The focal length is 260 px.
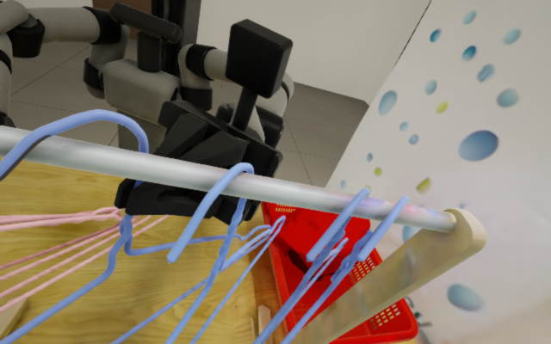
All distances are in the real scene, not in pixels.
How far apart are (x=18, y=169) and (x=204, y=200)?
775 millimetres

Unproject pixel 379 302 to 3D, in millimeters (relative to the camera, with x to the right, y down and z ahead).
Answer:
(81, 102, 202)

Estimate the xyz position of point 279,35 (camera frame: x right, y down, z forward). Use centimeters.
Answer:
(0.3, -9.6, 18.2)

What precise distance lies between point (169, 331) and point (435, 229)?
0.480 m

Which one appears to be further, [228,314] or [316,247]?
[228,314]

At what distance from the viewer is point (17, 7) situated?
0.475 m

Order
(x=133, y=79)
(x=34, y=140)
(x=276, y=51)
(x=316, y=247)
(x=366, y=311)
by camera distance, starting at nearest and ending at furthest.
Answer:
(x=34, y=140) < (x=316, y=247) < (x=276, y=51) < (x=366, y=311) < (x=133, y=79)

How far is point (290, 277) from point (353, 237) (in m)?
0.185

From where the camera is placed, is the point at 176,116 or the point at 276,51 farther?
the point at 176,116

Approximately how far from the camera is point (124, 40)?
2.421 ft

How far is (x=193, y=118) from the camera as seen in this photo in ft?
0.602

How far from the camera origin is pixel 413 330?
0.474 meters

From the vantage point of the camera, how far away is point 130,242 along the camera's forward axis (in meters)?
0.156

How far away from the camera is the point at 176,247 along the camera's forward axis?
0.345 ft

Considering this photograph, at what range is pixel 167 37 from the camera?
0.651 meters

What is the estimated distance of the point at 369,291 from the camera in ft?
0.706

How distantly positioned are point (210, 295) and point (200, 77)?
55.6cm
